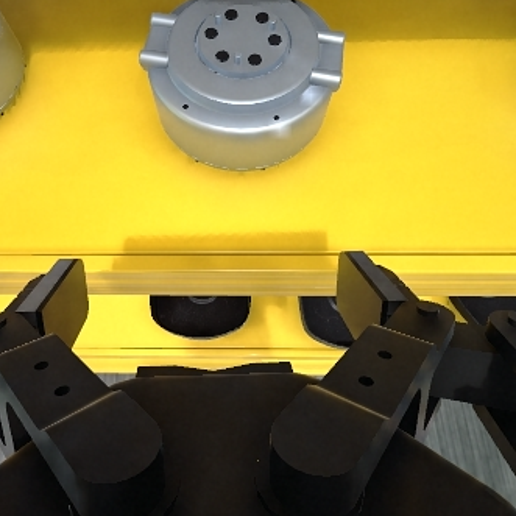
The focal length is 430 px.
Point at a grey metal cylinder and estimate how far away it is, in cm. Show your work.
Pixel: (217, 53)
Edge pixels: (143, 46), (328, 105)
Span in pixels = √((328 - 143)² + (105 - 46)²) = 194 px
Real span ≈ 9.4 cm
Distance from the camera = focal length × real span / span in pixels = 430 × 9.4 / 194 = 20.8 cm
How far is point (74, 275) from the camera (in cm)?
13.4
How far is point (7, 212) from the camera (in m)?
0.223
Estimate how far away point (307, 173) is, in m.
0.227
